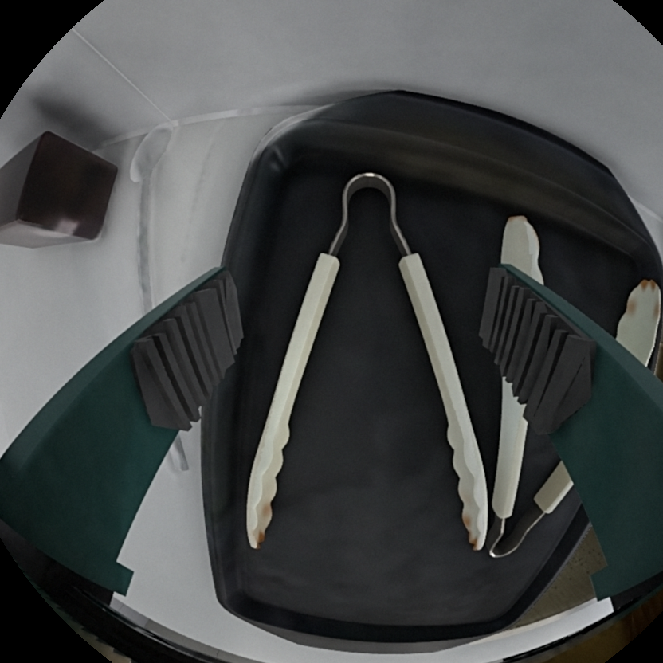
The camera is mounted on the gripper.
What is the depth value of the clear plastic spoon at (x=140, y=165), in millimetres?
146 millimetres
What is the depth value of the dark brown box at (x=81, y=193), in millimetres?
127 millimetres
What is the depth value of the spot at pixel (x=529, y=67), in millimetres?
65 millimetres
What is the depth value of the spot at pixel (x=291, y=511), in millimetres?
157 millimetres
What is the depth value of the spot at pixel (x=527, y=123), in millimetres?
102 millimetres
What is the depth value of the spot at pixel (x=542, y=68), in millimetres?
62 millimetres
